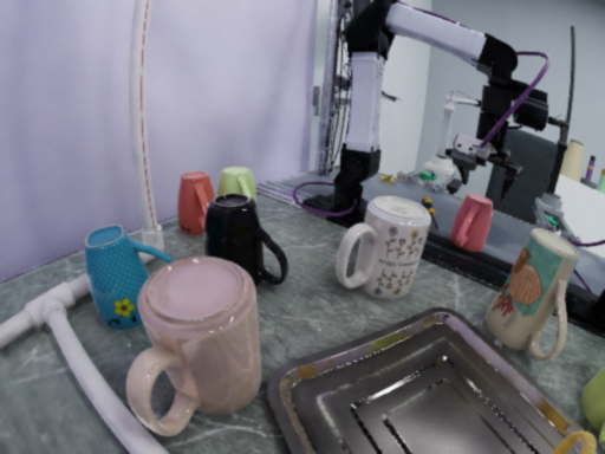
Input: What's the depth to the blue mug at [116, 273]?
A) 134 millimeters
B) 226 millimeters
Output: B)
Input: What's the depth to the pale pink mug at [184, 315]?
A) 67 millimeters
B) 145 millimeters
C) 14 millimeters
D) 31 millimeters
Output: B)
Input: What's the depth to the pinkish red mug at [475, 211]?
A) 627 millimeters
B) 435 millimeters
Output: B)
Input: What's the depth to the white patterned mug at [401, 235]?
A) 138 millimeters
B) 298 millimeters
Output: B)
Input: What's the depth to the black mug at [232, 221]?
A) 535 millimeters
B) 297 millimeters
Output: B)
